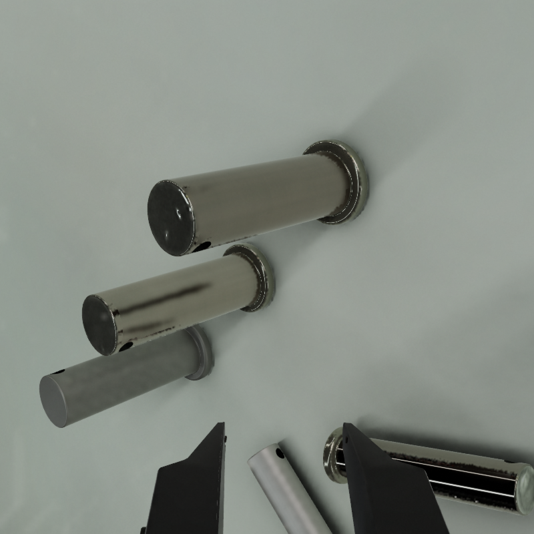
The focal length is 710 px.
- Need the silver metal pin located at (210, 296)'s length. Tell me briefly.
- close to 2.7 inches
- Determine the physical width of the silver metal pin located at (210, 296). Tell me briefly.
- 0.8 inches or so.
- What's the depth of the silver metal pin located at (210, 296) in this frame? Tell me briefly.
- Roughly 9.2 inches.
